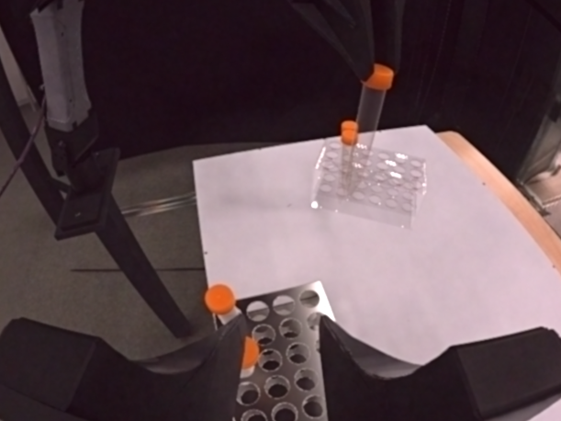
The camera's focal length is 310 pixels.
Sideways move to line up with the surface at x=309, y=330, please. Answer in a sentence. Measured left/right from the fingertips, the surface at x=309, y=330 sits 0.9 in to the right.
Distance from the jaw tips to the clear tube @ x=372, y=100 along the approach axis? Answer in a sentence. The along-axis distance from the fingertips to the clear tube @ x=372, y=100 works out to 4.6 in.
Looking down from my wrist, is the surface at x=385, y=36 off to my left? No.
How much do the fingers need to go left or right to get in line with the clear tube @ x=372, y=100? Answer in a sentence. Seen from the wrist camera, the clear tube @ x=372, y=100 is offset from the fingertips by 2.3 in to the right.
Tell me the sideways offset of the clear plastic tube rack @ x=365, y=198 relative to the end effector. Answer in a sentence. The side-to-side move that centers the gripper on the clear plastic tube rack @ x=365, y=198 is 4.3 in to the right.
Does the surface at x=335, y=301 lie on the left-hand or right-hand side of the gripper? Tell me briefly. The surface at x=335, y=301 lies to the gripper's right.
